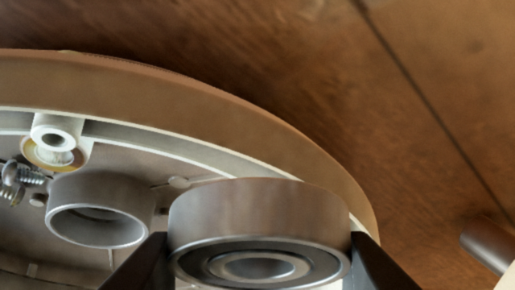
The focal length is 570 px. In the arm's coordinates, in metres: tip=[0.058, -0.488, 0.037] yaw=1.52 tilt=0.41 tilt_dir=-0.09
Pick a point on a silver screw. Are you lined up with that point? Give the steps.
Silver screw: at (8, 174)
Spot straight below the gripper: (263, 4)
Gap right in the image ≈ -0.082 m
Gap up in the image ≈ -0.063 m
Image right, in the arm's axes = (cos(yaw), sin(yaw)) = (cos(1.52), sin(1.52)) = (0.051, 0.999)
Image up, in the arm's axes = (-sin(yaw), cos(yaw)) = (-0.999, 0.051)
Move = gap right × image right + gap up × image up = -0.082 × (0.051, 0.999) + (-0.063) × (-0.999, 0.051) = (0.059, -0.085) m
New position = tip + move = (0.058, -0.488) + (0.059, -0.085) = (0.117, -0.573) m
Distance to move = √(0.059² + (-0.085)²) = 0.103 m
Lined up (within 0.02 m)? 0.103 ≥ 0.02, so no
